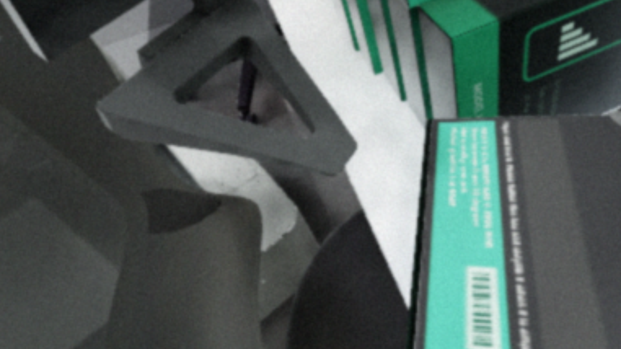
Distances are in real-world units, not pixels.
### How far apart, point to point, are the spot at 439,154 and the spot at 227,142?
3.3 inches

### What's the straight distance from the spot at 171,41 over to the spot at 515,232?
5.4 inches

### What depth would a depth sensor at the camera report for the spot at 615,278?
4.7 inches

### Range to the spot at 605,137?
5.8 inches

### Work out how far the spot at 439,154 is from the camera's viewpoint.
6.7 inches

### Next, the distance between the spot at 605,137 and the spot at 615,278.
2.3 inches

